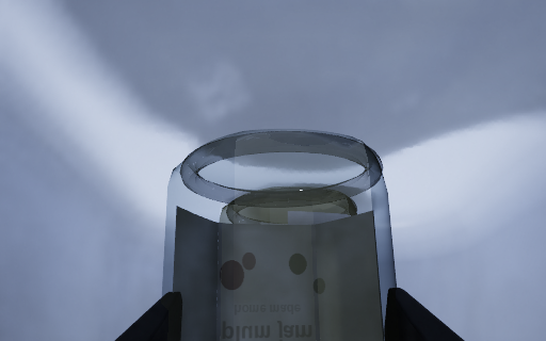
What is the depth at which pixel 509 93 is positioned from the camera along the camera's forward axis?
0.351 feet

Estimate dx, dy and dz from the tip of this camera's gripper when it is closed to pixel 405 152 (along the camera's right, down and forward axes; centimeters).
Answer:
(3.4, -3.7, 2.3)

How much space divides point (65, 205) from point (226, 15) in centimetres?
8.2

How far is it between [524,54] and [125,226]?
0.139m

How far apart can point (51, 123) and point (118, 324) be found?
0.089 m

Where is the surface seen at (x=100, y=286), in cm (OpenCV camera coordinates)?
(-5.7, 3.9, 16.6)

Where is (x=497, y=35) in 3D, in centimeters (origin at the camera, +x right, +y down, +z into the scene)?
(4.0, -2.4, 8.8)

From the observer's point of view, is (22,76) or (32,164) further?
(32,164)

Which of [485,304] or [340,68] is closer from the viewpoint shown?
[340,68]

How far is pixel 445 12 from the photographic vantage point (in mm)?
82

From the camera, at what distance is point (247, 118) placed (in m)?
0.117

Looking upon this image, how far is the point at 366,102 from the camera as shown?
0.110m

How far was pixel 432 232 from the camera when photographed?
0.622ft

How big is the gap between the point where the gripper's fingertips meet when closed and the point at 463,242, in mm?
91

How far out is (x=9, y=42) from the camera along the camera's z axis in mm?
87

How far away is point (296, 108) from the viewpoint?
11.2 cm

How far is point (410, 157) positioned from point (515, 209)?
3.3 cm

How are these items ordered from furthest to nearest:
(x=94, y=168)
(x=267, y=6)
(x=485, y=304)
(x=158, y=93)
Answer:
(x=485, y=304)
(x=94, y=168)
(x=158, y=93)
(x=267, y=6)

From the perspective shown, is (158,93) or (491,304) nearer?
(158,93)

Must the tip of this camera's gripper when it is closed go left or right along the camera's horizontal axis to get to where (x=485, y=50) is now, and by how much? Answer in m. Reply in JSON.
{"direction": "right", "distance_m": 0.037}

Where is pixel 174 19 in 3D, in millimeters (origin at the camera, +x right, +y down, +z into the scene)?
(-16, -25, 83)

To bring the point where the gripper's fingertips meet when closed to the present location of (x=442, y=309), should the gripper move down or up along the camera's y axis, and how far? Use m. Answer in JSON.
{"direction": "down", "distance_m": 0.019}

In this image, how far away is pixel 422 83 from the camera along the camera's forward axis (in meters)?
0.103

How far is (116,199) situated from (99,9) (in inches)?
3.72

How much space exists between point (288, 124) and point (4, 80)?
0.060m

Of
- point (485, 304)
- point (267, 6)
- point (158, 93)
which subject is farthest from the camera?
point (485, 304)

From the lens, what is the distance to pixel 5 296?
109 mm
